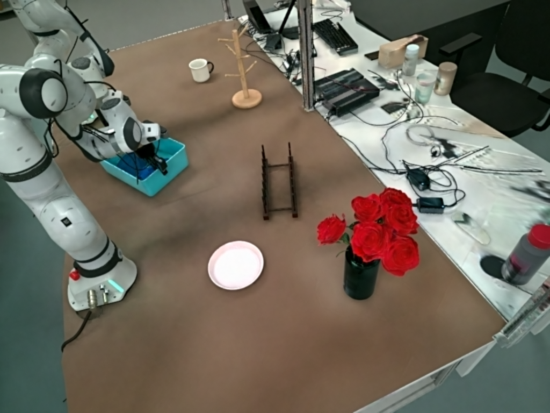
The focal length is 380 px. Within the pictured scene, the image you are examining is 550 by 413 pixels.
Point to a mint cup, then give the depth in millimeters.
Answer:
(425, 80), 1646 millimeters

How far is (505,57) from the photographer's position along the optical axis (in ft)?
6.995

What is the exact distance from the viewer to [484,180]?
1398 millimetres

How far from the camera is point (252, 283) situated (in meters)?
1.219

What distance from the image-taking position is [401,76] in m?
1.886

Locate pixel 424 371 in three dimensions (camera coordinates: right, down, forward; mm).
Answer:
(392, 433, 998)

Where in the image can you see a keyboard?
(341, 38)

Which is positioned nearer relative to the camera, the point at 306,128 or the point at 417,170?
the point at 417,170

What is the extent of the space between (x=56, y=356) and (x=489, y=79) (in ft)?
9.168

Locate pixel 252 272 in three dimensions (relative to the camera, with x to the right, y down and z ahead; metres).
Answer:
(-0.073, 0.215, 1.240)

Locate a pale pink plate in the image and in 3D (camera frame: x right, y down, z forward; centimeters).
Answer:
[229,262], at (-15.4, 18.8, 127.4)

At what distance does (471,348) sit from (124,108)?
123.7cm

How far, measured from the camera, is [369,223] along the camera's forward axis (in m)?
0.857

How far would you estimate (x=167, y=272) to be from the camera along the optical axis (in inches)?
50.30

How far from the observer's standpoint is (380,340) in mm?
1062

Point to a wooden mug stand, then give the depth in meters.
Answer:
[243, 99], 1.872 meters

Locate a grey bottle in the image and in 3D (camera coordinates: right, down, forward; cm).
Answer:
(533, 250), at (68.5, 11.6, 100.6)

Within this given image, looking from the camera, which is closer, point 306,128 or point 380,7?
point 306,128

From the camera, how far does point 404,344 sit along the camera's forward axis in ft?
3.433

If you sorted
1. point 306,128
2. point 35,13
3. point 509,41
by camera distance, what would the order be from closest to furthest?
point 35,13 → point 306,128 → point 509,41

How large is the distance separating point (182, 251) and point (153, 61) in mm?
1427

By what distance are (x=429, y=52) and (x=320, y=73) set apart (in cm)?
81.7
